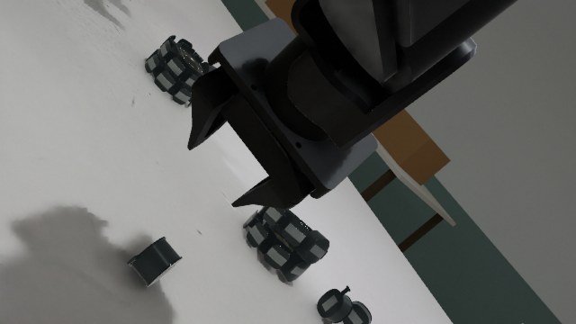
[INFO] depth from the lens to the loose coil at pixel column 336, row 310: 66 centimeters
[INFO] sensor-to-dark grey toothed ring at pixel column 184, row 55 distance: 84 centimeters
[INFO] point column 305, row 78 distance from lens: 31 centimeters
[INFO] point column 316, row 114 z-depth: 32 centimeters
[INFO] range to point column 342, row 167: 35 centimeters
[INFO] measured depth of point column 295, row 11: 31 centimeters
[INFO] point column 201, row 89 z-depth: 36 centimeters
